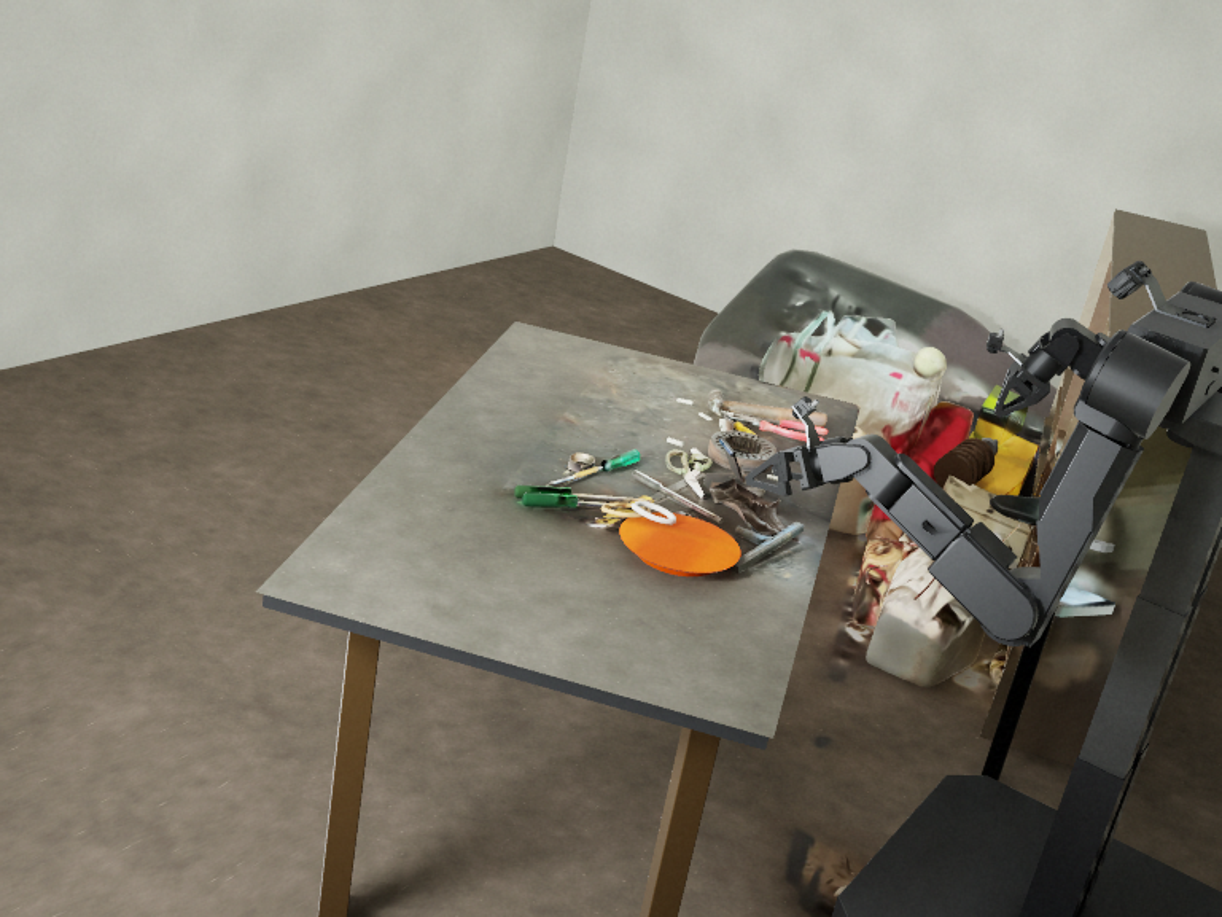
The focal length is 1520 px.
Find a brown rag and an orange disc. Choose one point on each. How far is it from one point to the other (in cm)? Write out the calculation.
Brown rag: pixel (748, 508), depth ~ 266.4 cm
Orange disc: pixel (704, 538), depth ~ 254.6 cm
Gap across the image ~ 9.7 cm
Depth gap = 266.4 - 254.6 = 11.8 cm
Distance = sqrt(gap across the image**2 + depth gap**2) = sqrt(9.7**2 + 11.8**2) = 15.3 cm
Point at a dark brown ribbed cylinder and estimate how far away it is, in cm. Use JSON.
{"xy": [969, 467], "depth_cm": 413.6}
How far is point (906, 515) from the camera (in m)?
2.274
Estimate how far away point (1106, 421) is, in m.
2.105
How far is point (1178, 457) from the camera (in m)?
3.159
